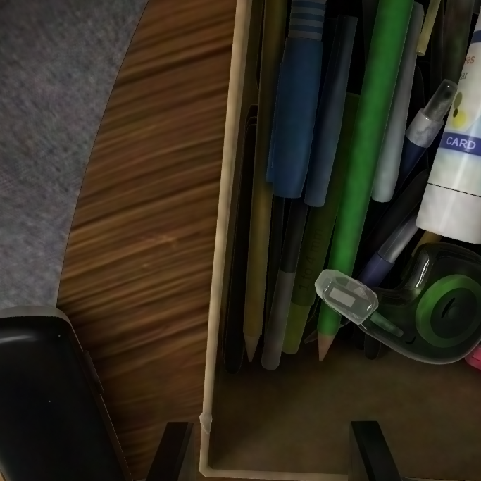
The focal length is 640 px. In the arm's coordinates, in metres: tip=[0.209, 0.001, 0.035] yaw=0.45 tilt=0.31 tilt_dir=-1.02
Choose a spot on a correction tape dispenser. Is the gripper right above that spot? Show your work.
Correction tape dispenser: at (446, 279)
Going straight down, the gripper lands at: (264, 286)
Offset right in the picture: about 0.070 m
Offset up in the picture: about 0.001 m
Picture right, in the arm's axes = (cos(yaw), sin(yaw)) = (cos(0.45), sin(0.45)) = (0.900, 0.435)
Picture up, in the arm's axes = (-sin(yaw), cos(yaw)) = (-0.435, 0.900)
Move = offset right * picture right + offset up * picture up = 0.070 * (0.900, 0.435) + 0.001 * (-0.435, 0.900) = (0.063, 0.031) m
Target = tip + move = (0.209, 0.001) + (0.063, 0.031) = (0.272, 0.032) m
Length of the move = sqrt(0.063^2 + 0.031^2) = 0.070 m
Lined up (within 0.02 m)? 0.070 >= 0.02, so no
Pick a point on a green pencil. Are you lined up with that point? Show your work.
Green pencil: at (389, 38)
Going straight down, the gripper lands at: (264, 286)
Offset right in the picture: about 0.039 m
Offset up in the picture: about 0.090 m
Picture right, in the arm's axes = (cos(yaw), sin(yaw)) = (cos(0.45), sin(0.45)) = (0.900, 0.435)
Picture up, in the arm's axes = (-sin(yaw), cos(yaw)) = (-0.435, 0.900)
Move = offset right * picture right + offset up * picture up = 0.039 * (0.900, 0.435) + 0.090 * (-0.435, 0.900) = (-0.004, 0.098) m
Target = tip + move = (0.209, 0.001) + (-0.004, 0.098) = (0.205, 0.099) m
Length of the move = sqrt((-0.004)^2 + 0.098^2) = 0.098 m
Lined up (within 0.02 m)? 0.098 >= 0.02, so no
